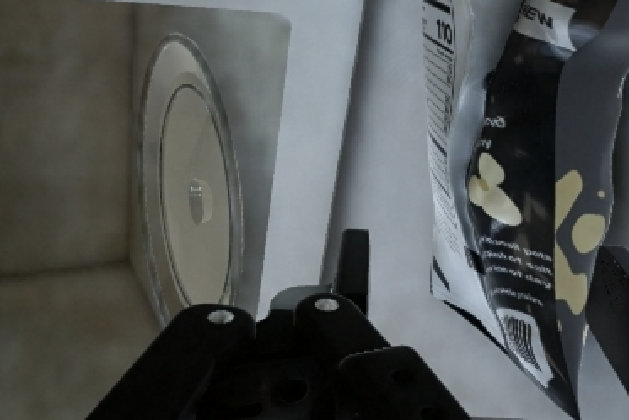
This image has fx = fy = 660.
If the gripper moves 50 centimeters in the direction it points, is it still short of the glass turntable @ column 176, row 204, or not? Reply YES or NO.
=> NO.
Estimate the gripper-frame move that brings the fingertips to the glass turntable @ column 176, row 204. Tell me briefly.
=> Move 0.177 meters left, 0.104 meters down and 0.319 meters forward.
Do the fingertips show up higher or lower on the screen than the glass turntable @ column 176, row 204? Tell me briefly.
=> In the camera image, the fingertips appear lower than the glass turntable @ column 176, row 204.
